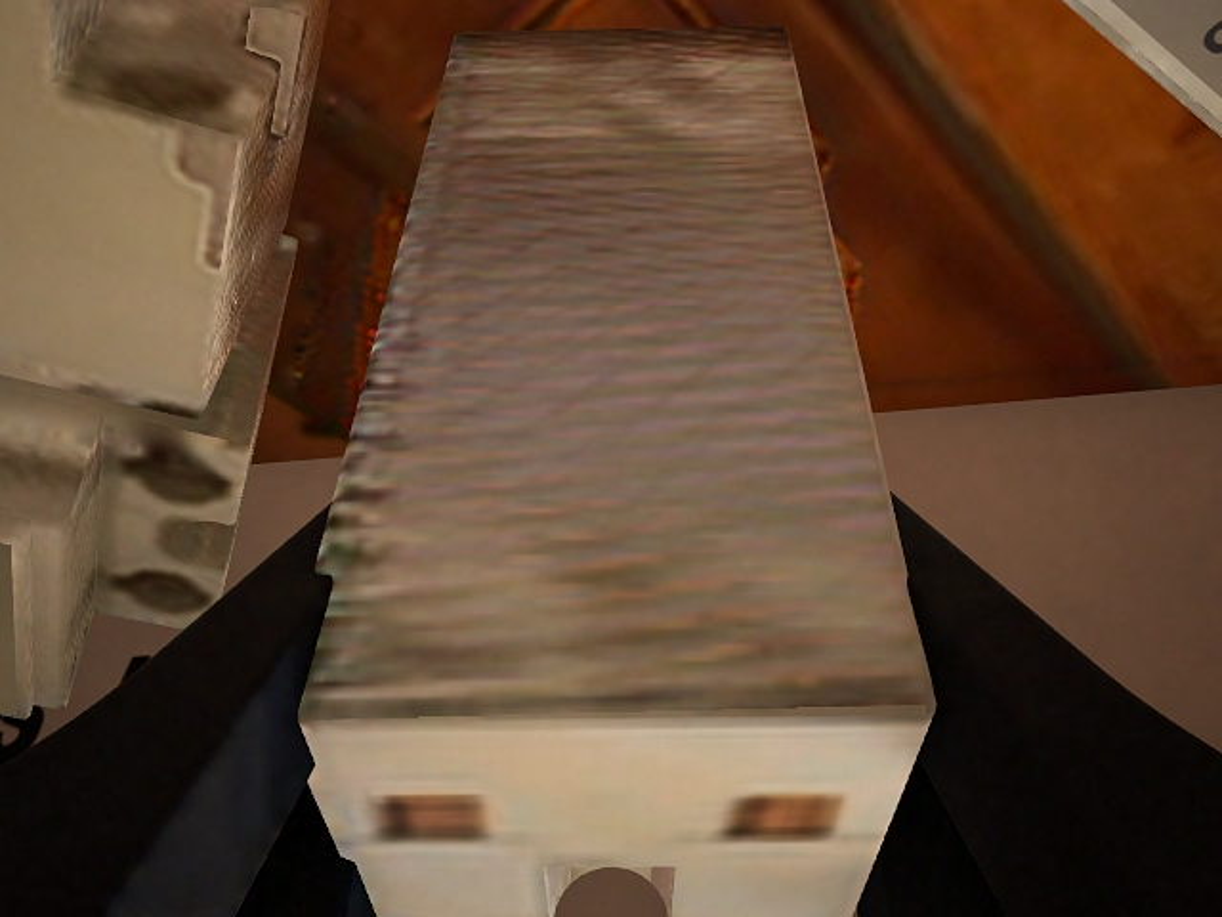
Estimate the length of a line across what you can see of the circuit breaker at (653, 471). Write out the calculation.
Physical size ≈ 3.5 cm
Opposite edges: (339, 471), (885, 471)
Apparent size = 885 − 339 = 546 px
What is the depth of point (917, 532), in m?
0.076
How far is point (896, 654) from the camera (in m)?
0.065
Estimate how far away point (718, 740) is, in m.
0.065
